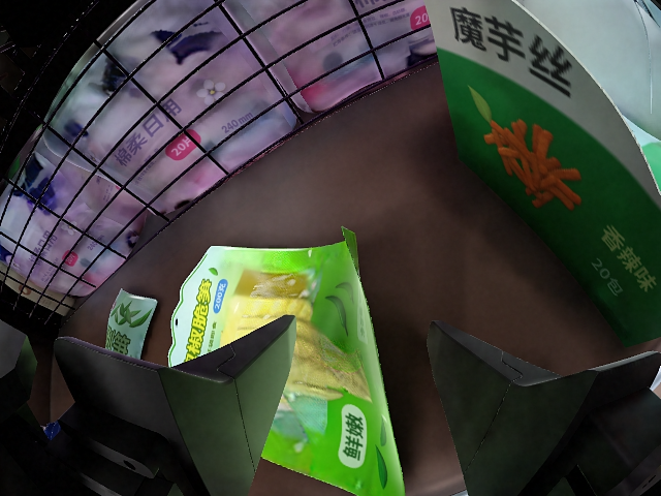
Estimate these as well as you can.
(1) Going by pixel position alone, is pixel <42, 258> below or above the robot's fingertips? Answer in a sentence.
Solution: In the picture, pixel <42, 258> is above the robot's fingertips.
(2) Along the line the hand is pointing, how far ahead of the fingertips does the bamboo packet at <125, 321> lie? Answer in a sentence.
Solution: Counting only the direction the gripper points, the bamboo packet at <125, 321> is ahead of the jaw tips by 103 mm.
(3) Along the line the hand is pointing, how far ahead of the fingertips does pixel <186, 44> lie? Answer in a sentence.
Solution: Counting only the direction the gripper points, pixel <186, 44> is ahead of the jaw tips by 106 mm.
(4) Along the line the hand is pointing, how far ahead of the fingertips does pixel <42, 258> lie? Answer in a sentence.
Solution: Counting only the direction the gripper points, pixel <42, 258> is ahead of the jaw tips by 128 mm.
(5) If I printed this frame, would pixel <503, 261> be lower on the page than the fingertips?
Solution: No.
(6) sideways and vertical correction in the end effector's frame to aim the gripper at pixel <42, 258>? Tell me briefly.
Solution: You'd move 410 mm to the left and 20 mm down.
